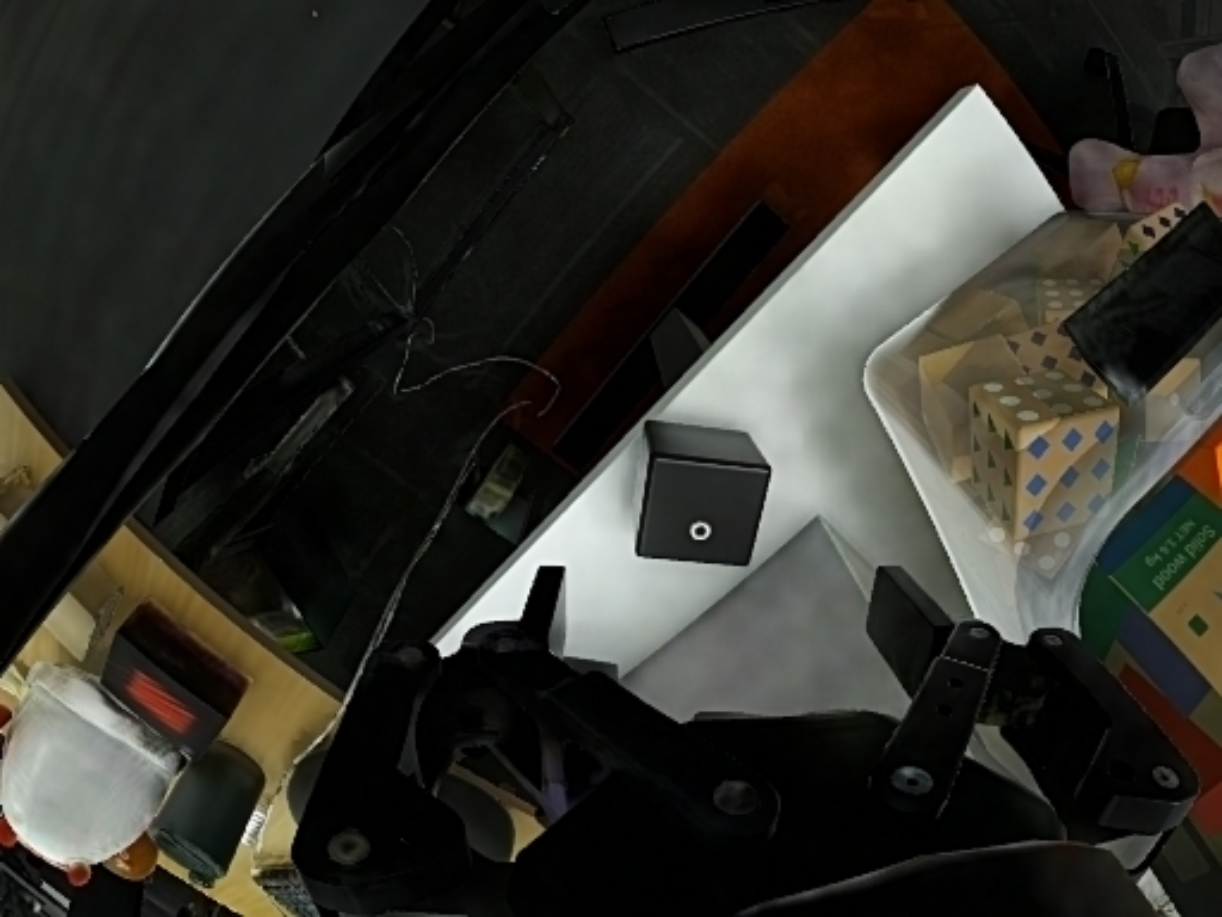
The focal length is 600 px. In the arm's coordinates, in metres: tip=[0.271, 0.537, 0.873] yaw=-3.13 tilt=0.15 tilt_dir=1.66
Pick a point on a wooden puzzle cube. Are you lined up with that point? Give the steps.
Wooden puzzle cube: at (1017, 416)
Spot straight below the gripper: (634, 269)
Offset right in the image ≈ 0.137 m
Offset up in the image ≈ 0.035 m (as if seen from straight overhead; perspective puts the point's pixel below the landing spot)
Image right, in the arm's axes = (cos(yaw), sin(yaw)) = (cos(-3.13), sin(-3.13)) = (-1.000, -0.012)
Image up, in the arm's axes = (-sin(yaw), cos(yaw)) = (0.012, -1.000)
Move = offset right * image right + offset up * image up = 0.137 * (-1.000, -0.012) + 0.035 * (0.012, -1.000) = (-0.137, -0.037) m
Goal = tip + move = (0.271, 0.537) + (-0.137, -0.037) = (0.134, 0.500) m
Length of the move = sqrt((-0.137)^2 + (-0.037)^2) = 0.142 m
Lined up (within 0.02 m)? 0.142 >= 0.02, so no
